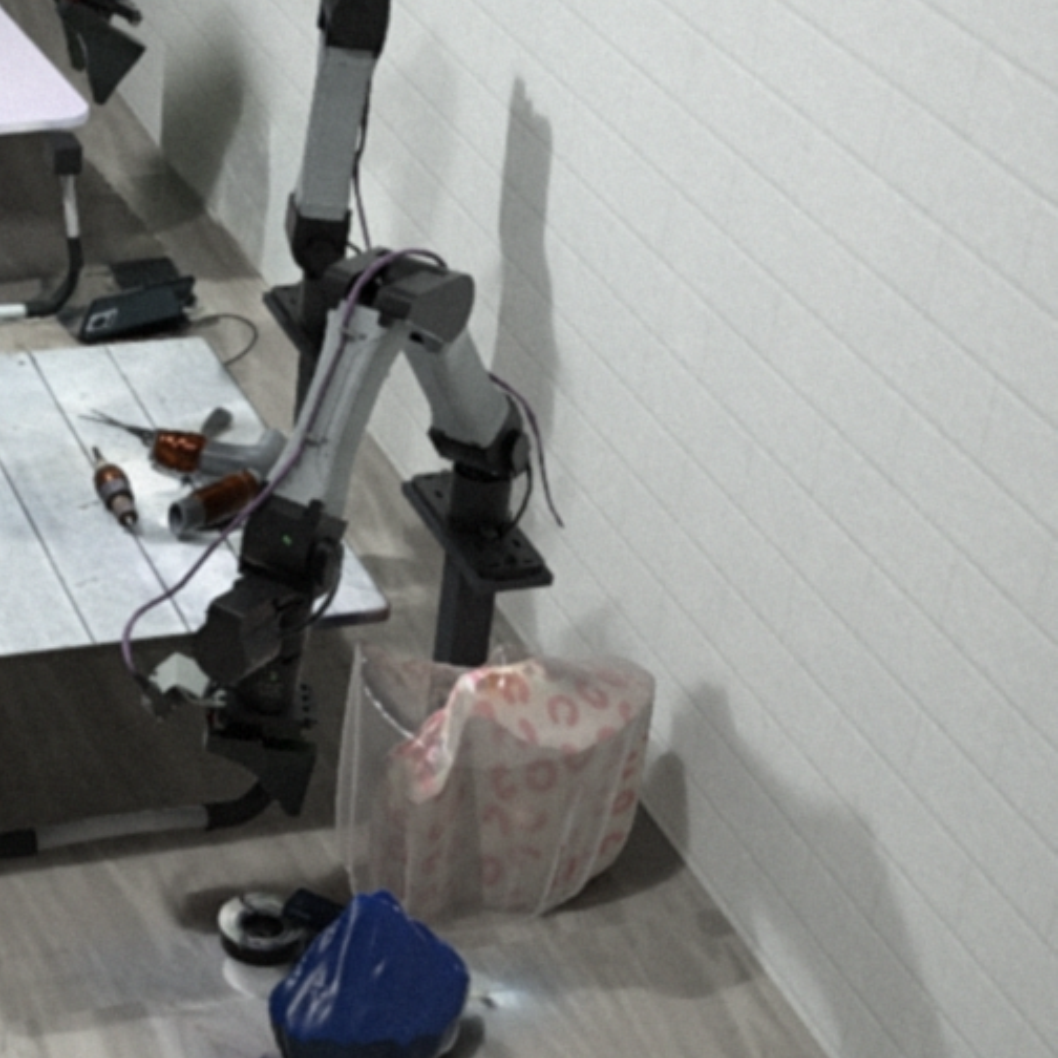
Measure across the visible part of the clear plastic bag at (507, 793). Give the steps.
Physical size ≈ 30.2 cm
Endpoints: (338, 776), (635, 806)
Size in pixels = √((635 − 338)² + (806 − 776)²) = 299 px
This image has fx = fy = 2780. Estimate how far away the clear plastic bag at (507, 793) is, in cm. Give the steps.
Distance from the camera = focal length × physical size / size in pixels = 2780 × 30.2 / 299 = 280.8 cm
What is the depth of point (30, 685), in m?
3.052
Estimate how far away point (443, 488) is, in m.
2.833
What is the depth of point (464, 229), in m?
3.214
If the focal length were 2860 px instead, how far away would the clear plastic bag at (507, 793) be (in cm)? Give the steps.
Distance from the camera = focal length × physical size / size in pixels = 2860 × 30.2 / 299 = 288.9 cm
